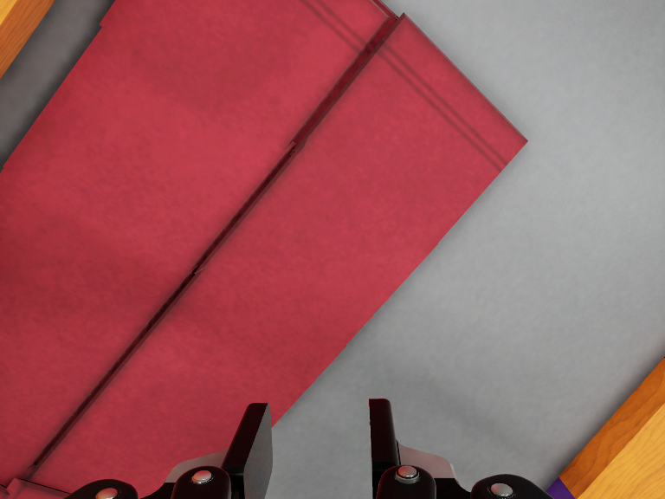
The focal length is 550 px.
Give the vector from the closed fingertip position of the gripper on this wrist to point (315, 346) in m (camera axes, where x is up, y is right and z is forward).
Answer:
(0.005, -0.005, 0.114)

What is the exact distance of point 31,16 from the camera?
0.640ft

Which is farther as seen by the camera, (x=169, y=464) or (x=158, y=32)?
(x=169, y=464)

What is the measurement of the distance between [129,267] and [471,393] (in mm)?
203

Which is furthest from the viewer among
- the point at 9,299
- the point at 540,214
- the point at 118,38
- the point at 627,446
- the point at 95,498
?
the point at 627,446

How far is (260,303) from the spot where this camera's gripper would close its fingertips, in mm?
106

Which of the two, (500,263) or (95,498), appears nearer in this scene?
(95,498)

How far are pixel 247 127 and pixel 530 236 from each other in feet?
0.520

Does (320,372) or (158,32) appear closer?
(158,32)

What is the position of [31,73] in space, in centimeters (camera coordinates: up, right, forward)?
(7.0, -11.9, 21.5)

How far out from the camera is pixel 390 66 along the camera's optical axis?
232mm

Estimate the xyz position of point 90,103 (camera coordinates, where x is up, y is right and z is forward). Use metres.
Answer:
(0.058, -0.095, 0.215)

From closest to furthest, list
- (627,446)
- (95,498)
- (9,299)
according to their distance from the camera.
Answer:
1. (95,498)
2. (9,299)
3. (627,446)

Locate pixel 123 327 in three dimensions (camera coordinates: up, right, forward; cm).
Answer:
(-3.6, -9.7, 25.2)

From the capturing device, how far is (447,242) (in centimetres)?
27.9

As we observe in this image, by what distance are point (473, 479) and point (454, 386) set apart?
0.075m

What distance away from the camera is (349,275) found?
0.265 metres

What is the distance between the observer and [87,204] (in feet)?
0.751

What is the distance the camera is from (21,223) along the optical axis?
226mm

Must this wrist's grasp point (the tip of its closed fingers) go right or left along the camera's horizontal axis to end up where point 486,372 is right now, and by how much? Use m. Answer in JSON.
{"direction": "right", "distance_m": 0.093}

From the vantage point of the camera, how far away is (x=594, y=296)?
0.311 metres

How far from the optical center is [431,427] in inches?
12.71

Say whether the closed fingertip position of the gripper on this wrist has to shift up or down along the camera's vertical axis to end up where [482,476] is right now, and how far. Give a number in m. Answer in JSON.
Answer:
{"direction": "down", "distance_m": 0.090}

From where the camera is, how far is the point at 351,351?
0.959ft

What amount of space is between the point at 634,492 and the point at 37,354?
1.178 feet

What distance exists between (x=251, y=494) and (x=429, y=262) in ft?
0.568

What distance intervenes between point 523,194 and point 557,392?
5.26 inches
